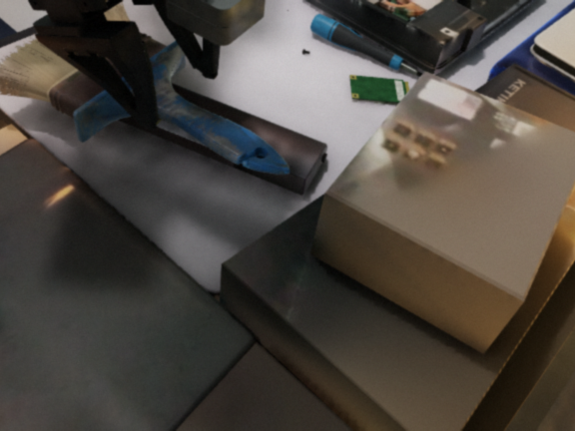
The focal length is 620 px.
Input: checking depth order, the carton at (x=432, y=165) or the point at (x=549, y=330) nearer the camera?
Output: the carton at (x=432, y=165)
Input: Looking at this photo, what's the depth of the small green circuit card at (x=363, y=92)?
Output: 51.4 cm
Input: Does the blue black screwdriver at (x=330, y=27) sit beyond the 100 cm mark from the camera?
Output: no
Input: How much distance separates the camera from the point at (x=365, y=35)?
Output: 56.5 cm
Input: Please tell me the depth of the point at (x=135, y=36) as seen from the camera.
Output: 34.3 cm
